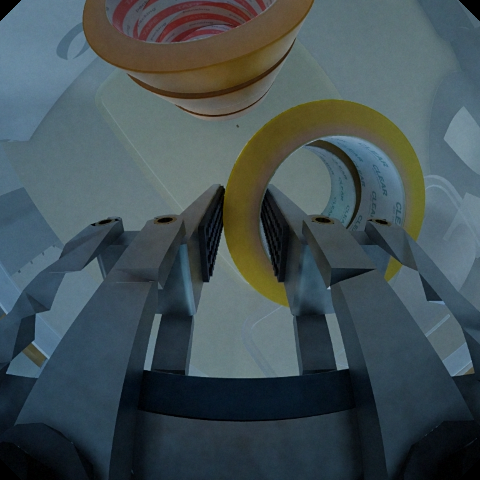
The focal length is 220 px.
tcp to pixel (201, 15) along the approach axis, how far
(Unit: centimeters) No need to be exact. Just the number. 3
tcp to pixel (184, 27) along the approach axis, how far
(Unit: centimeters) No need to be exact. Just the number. 4
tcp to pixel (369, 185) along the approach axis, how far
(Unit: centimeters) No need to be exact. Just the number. 1
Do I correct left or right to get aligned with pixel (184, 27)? left
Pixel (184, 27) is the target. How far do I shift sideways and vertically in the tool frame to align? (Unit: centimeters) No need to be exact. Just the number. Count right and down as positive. (-5, -14)
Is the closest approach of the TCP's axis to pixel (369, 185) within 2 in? No
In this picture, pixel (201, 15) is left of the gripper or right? left
